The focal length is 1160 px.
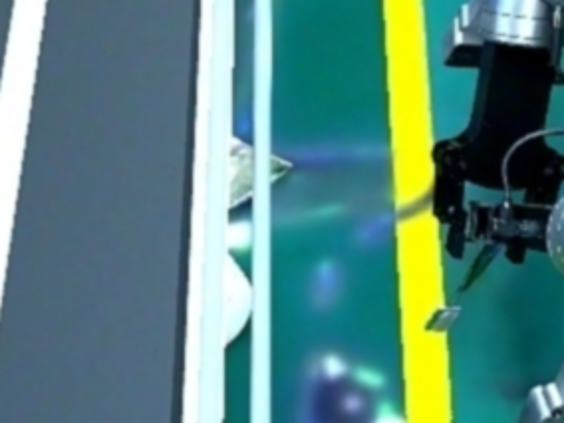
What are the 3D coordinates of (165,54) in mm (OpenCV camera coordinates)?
(-59, -79, 588)

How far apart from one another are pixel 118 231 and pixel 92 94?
0.090m

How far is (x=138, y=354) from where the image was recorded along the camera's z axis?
1.628 ft

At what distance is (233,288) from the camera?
1016 millimetres

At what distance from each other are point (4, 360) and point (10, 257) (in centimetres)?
5.6

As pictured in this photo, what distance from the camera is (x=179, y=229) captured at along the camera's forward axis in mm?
525

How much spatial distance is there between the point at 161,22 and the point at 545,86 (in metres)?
0.304

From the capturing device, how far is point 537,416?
2.141 feet

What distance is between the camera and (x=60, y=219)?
1.812ft

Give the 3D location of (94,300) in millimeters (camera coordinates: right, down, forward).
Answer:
(-85, 41, 519)

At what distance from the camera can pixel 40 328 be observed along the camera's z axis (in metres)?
0.521

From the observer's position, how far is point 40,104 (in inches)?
23.58

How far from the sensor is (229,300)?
3.317ft

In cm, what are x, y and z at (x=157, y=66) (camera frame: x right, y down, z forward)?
(-6.3, -7.3, 58.5)

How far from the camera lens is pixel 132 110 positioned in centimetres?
57.5
